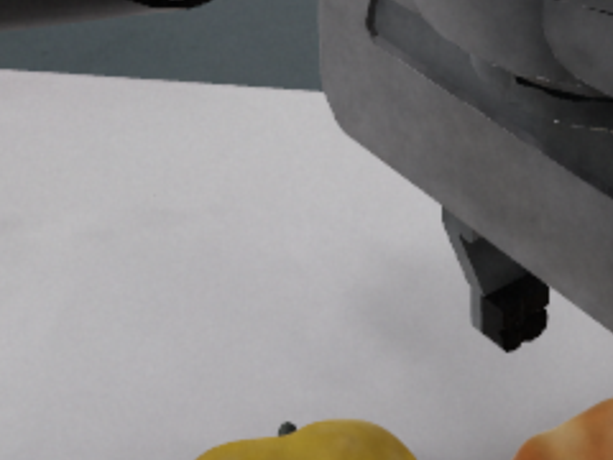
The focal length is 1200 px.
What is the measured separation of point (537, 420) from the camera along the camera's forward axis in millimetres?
393

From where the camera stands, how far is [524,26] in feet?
0.732

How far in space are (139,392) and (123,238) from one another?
8.7 cm

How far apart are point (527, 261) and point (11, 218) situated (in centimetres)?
27.1

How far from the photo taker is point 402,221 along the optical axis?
0.485 metres

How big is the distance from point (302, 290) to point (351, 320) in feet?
0.084

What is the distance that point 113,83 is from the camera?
583 millimetres

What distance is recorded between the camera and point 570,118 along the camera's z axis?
0.799 ft

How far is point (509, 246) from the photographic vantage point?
299 mm

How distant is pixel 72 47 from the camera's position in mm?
2167

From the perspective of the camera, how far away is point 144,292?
1.515 feet

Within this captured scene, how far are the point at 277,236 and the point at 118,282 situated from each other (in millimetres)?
63

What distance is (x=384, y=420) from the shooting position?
40.0 centimetres

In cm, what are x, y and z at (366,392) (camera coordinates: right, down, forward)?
(2.0, 5.5, 41.1)

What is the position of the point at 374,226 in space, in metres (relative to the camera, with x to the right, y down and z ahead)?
(0.027, -0.001, 0.484)

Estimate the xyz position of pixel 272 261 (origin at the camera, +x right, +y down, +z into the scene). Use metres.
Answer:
(-0.013, 0.013, 0.471)
